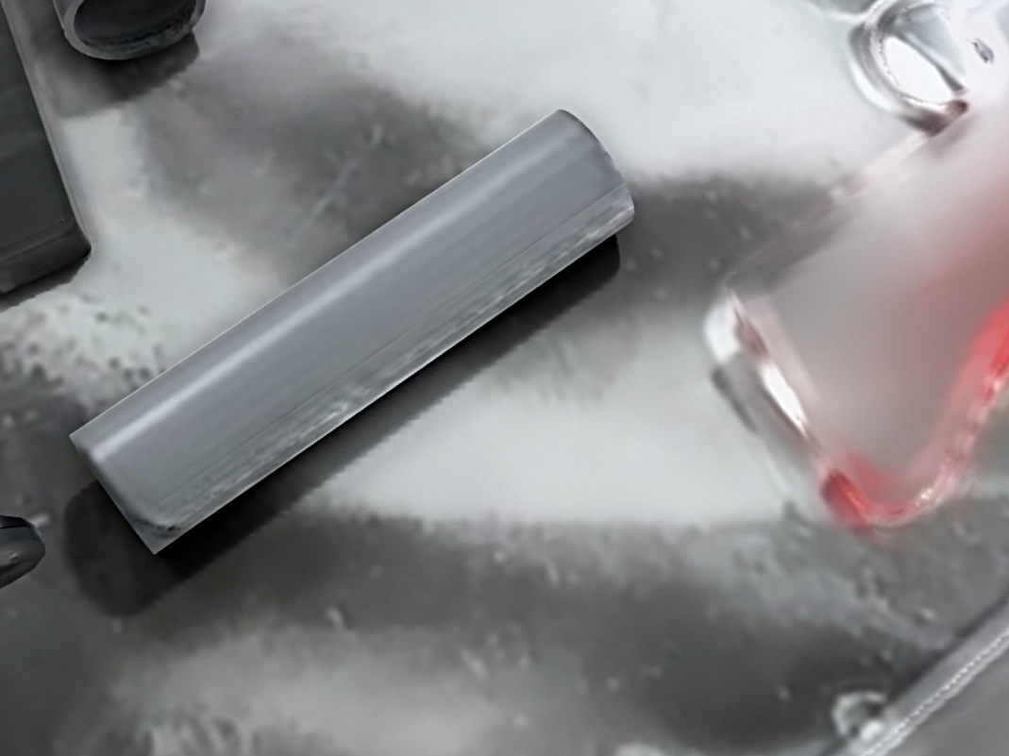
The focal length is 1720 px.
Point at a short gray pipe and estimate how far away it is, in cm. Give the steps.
Pixel: (457, 236)
Endpoints: (109, 496), (608, 153)
Size in the image = sqrt((608 - 109)^2 + (496 - 153)^2) = 606 px
Actual size: about 9.1 cm
Depth = focal length * actual size / size in the image = 1720 * 9.1 / 606 = 25.8 cm
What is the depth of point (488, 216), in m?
0.264
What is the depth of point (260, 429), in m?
0.254
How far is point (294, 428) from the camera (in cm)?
25.7
